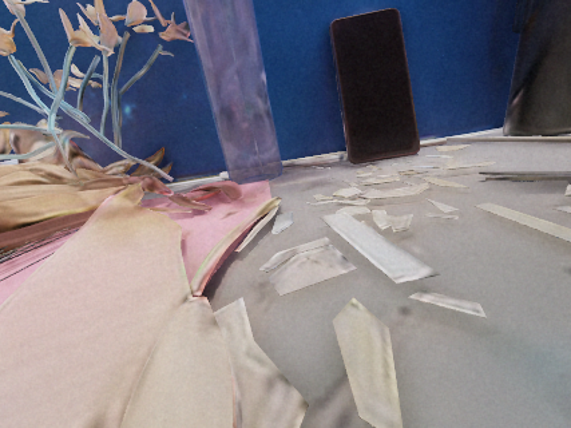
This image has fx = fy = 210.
depth from camera for the translucent bottle at (x=226, y=34) approximately 17.7cm
What's the camera's distance to the small white paper strip at (x=367, y=240)? approximately 6.9cm
Give me the range from the camera to the flower branch at (x=138, y=16). approximately 21.1cm
how far the flower branch at (x=138, y=16) from the translucent bottle at (x=226, y=34) approximately 10.8cm
